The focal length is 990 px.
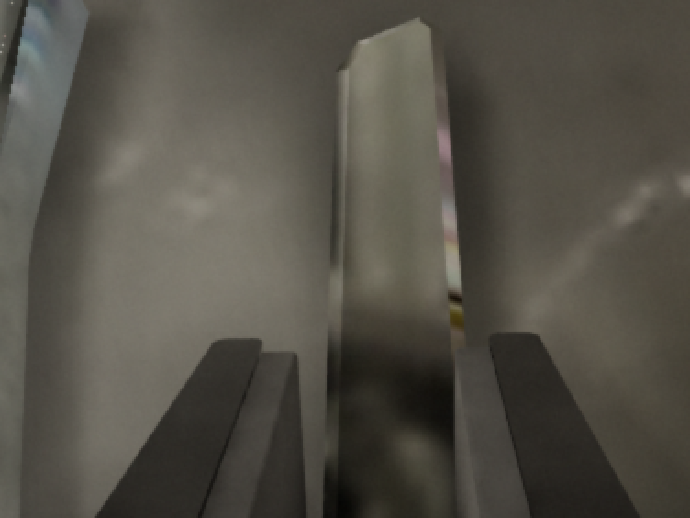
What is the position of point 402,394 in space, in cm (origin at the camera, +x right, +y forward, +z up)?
(0.5, 8.9, -1.2)

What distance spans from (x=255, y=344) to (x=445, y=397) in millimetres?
18

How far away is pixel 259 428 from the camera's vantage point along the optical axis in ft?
0.231

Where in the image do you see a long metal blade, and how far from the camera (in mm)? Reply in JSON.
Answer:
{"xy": [24, 59], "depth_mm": 103}

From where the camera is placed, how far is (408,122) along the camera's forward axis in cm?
9.8

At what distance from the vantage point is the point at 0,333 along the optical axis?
10.0cm

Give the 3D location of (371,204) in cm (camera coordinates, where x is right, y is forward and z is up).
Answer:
(0.3, 9.5, 0.5)

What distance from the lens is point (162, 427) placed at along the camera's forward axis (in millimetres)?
70

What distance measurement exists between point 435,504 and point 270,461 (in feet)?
0.079

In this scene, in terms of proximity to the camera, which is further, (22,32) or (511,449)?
(22,32)

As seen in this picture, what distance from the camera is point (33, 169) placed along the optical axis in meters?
0.108

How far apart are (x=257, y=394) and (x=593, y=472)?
0.028 metres

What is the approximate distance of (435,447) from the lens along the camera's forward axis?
3.45 inches

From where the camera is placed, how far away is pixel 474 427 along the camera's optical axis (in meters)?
0.069

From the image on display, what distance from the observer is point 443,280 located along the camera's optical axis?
9.2 cm

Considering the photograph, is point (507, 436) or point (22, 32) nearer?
point (507, 436)
